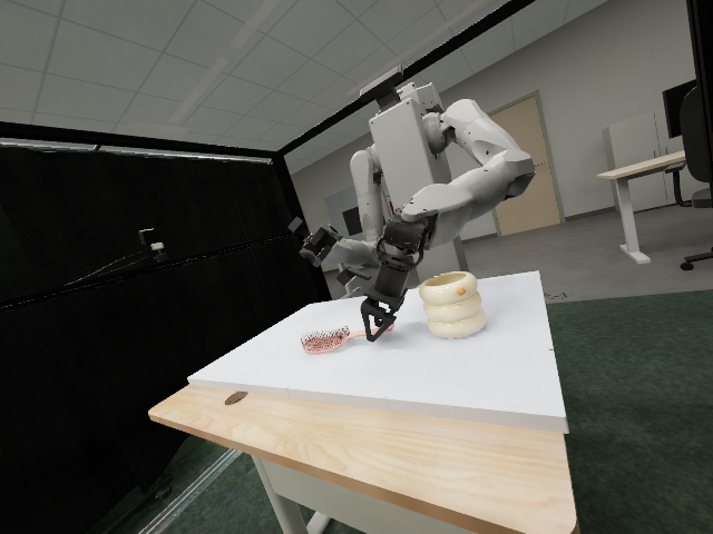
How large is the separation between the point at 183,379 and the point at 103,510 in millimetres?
546

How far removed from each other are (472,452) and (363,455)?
0.398 feet

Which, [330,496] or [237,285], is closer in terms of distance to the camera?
[330,496]

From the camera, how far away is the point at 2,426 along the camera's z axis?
0.991 meters

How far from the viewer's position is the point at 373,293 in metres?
0.502

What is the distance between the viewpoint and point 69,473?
109.3 cm

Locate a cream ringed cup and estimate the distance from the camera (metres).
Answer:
(445, 309), 0.464 metres

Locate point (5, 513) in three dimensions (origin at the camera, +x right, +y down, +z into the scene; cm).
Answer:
(-123.0, 86.3, 94.6)

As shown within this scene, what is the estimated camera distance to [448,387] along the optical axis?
355 mm

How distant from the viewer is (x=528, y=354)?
371mm

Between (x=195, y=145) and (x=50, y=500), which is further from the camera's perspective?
(x=195, y=145)

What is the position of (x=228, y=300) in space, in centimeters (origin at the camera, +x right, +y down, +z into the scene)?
(-77.9, 20.8, 165.2)

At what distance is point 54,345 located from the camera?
3.736 ft

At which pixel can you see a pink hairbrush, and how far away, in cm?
[322, 347], 58.1 cm

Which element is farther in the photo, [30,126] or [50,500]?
[50,500]

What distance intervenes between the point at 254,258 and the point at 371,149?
1.119 metres

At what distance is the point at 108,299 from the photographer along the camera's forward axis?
47.95 inches

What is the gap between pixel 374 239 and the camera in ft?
4.228

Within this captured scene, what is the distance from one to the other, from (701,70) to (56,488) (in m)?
2.823
